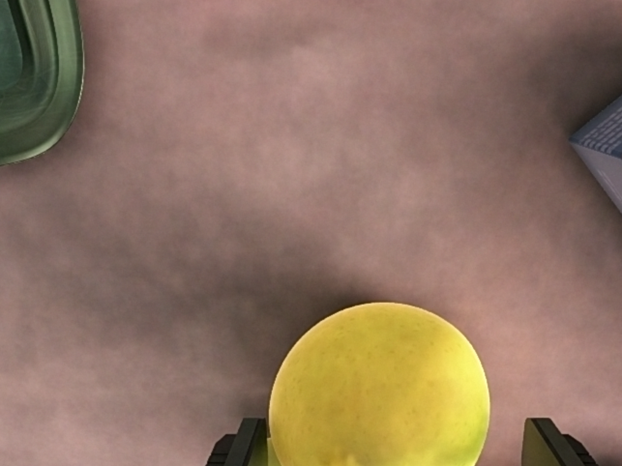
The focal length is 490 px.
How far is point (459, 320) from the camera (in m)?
0.20
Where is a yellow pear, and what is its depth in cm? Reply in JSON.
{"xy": [393, 397], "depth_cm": 13.7}
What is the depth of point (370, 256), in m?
0.19
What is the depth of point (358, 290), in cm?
19.8
